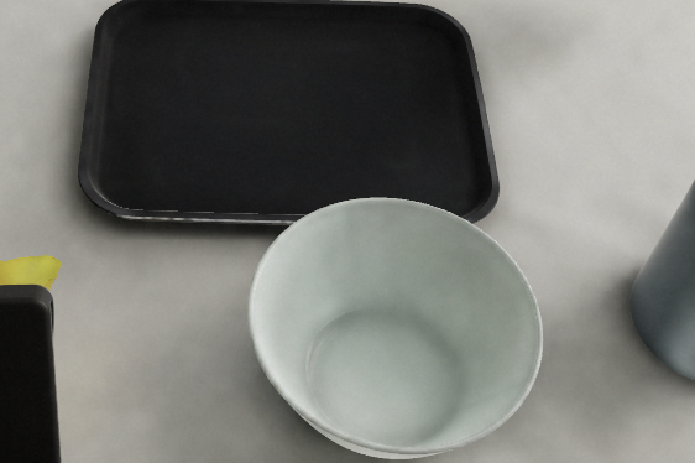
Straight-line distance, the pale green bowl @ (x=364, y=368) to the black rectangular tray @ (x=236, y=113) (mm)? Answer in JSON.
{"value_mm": 162}
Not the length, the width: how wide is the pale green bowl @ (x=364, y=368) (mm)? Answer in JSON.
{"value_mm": 118}
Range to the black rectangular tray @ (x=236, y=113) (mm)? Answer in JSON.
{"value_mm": 558}
